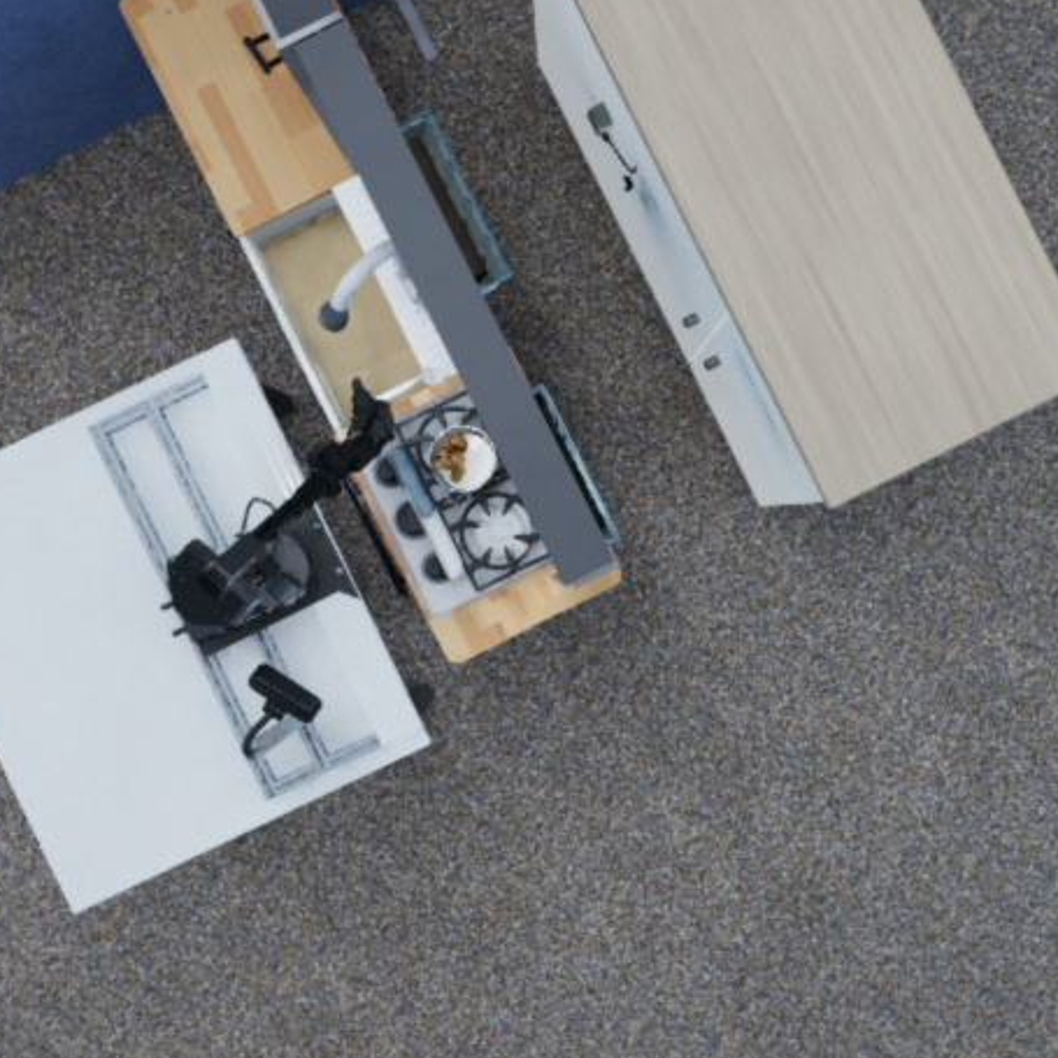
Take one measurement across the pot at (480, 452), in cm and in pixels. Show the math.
True size ≈ 9.8 cm
Edges: (437, 438), (484, 485)
Apparent size = √((484 - 437)² + (485 - 438)²) = 66 px
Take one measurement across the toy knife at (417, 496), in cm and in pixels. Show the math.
True size ≈ 20.3 cm
Edges: (393, 449), (458, 574)
Apparent size = √((458 - 393)² + (574 - 449)²) = 141 px
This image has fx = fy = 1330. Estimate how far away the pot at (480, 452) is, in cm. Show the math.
Depth = focal length × true size / apparent size = 1330 × 9.8 / 66 = 197.5 cm
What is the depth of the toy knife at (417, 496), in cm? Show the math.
Depth = focal length × true size / apparent size = 1330 × 20.3 / 141 = 191.5 cm
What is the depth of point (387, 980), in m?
2.50
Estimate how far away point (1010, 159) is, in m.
2.48
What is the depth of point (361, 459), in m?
1.66
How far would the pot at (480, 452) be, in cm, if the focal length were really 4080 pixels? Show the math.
Depth = focal length × true size / apparent size = 4080 × 9.8 / 66 = 605.8 cm
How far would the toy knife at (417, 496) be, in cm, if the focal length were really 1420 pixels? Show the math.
Depth = focal length × true size / apparent size = 1420 × 20.3 / 141 = 204.4 cm
